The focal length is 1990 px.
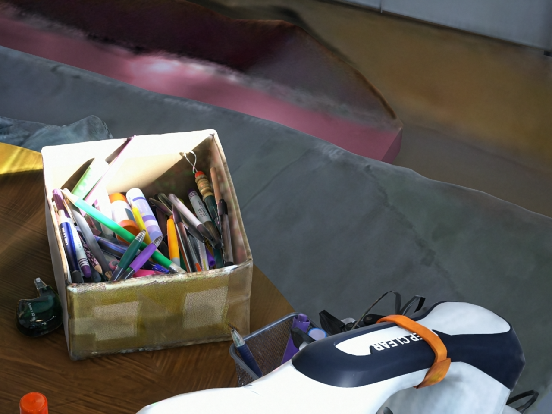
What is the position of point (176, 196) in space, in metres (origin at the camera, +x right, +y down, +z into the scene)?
(-0.117, -0.013, 2.319)

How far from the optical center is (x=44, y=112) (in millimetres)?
3205

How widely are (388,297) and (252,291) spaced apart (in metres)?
0.678

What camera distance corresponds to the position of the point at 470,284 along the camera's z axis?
2905mm

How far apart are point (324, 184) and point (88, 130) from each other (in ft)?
1.230

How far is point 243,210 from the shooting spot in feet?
9.889

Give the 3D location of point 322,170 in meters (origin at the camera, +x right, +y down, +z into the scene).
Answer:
(0.071, -0.056, 3.051)

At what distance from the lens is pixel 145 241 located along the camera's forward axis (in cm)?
219.4

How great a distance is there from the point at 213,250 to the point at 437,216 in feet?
2.772

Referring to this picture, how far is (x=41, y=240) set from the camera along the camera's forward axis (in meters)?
2.280

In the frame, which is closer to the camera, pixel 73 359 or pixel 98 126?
pixel 73 359

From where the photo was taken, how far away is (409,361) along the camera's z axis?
1.542 m

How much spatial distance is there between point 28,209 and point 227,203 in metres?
0.247

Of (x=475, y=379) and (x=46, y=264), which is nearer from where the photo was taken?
(x=475, y=379)

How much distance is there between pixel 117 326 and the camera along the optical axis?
2.111 metres

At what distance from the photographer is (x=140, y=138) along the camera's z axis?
7.394ft
